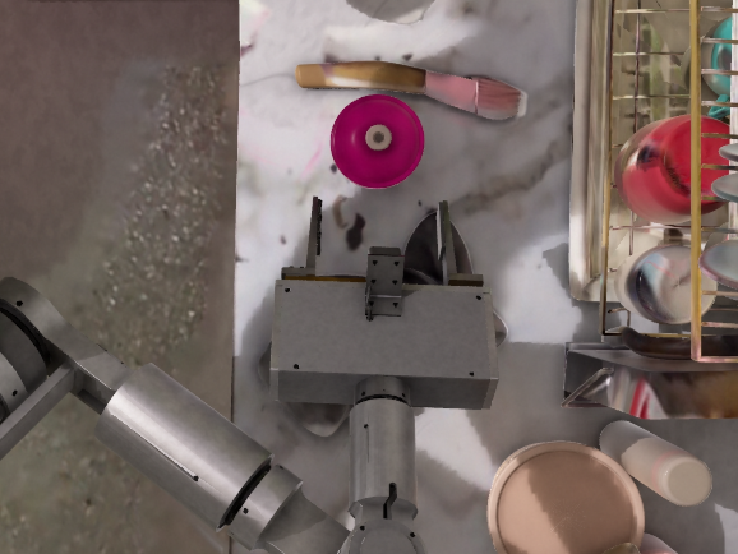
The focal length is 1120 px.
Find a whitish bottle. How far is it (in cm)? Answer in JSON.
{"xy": [654, 466], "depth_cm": 86.2}
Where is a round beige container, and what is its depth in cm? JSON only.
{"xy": [602, 525], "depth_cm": 95.4}
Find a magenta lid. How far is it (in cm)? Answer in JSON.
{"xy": [390, 151], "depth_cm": 91.8}
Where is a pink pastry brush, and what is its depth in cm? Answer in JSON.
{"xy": [492, 95], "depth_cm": 103.1}
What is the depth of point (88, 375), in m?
0.833
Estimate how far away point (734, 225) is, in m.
0.768
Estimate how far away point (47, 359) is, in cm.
84.0
